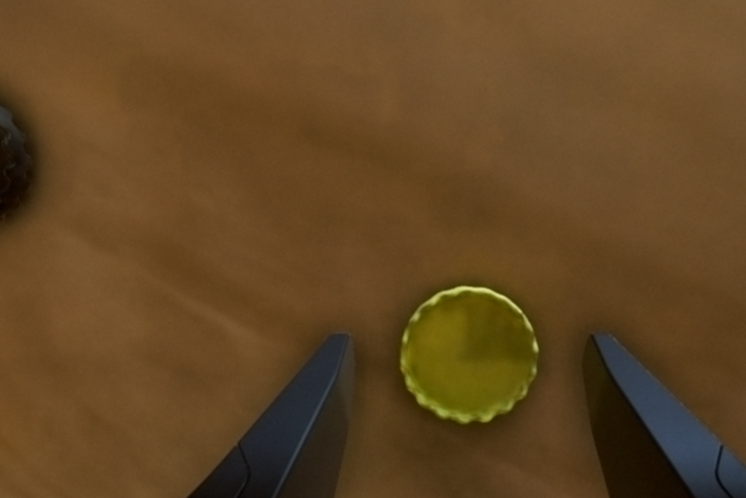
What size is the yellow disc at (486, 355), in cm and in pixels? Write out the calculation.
Physical span: about 3.2 cm
Opposite edges: (399, 355), (538, 355)
Apparent span = 538 - 399 = 139 px
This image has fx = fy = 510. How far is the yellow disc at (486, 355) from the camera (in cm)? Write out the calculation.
Depth = focal length * physical span / apparent span = 510 * 3.2 / 139 = 11.7 cm
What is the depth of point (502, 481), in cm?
12.9
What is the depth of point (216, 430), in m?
0.13
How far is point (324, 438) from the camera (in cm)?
9.2
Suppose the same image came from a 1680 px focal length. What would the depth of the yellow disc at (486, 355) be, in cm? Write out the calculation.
Depth = focal length * physical span / apparent span = 1680 * 3.2 / 139 = 38.7 cm
